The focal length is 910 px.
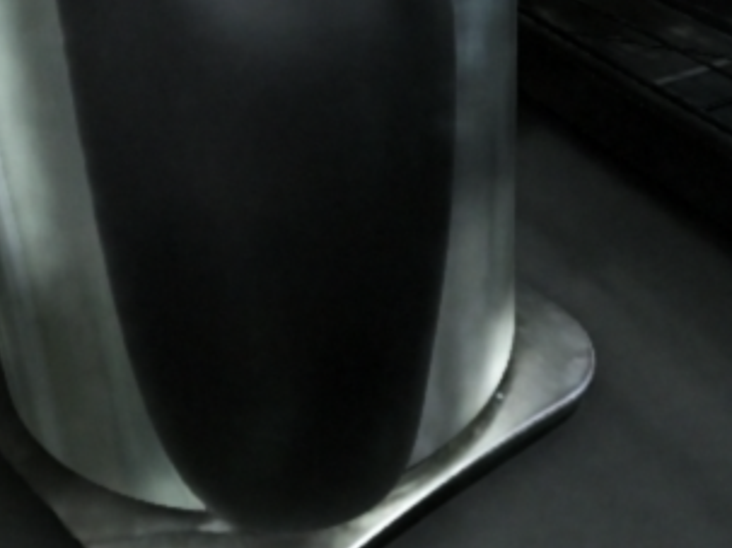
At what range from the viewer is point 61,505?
233 millimetres

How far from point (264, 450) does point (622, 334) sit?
0.728 feet

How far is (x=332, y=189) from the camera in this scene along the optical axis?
0.278ft

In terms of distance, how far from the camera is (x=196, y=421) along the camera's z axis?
103mm

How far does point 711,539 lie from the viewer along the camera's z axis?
0.807 feet

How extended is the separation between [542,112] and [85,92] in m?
0.364

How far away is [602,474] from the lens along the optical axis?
0.862 ft

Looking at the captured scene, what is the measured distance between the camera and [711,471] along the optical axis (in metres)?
0.264

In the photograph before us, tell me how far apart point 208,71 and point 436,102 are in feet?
0.071

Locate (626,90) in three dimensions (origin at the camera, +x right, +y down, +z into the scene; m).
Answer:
(0.091, -0.064, 0.342)

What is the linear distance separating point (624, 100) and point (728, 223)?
0.194 ft

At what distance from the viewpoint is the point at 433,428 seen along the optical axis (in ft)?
0.764

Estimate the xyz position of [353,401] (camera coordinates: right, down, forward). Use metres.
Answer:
(-0.002, 0.015, 0.106)

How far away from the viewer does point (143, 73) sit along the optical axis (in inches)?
3.09

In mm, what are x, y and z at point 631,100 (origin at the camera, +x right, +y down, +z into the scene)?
(95, -62, 350)

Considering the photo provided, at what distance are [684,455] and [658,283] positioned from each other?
0.079 m

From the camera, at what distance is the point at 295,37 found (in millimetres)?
79
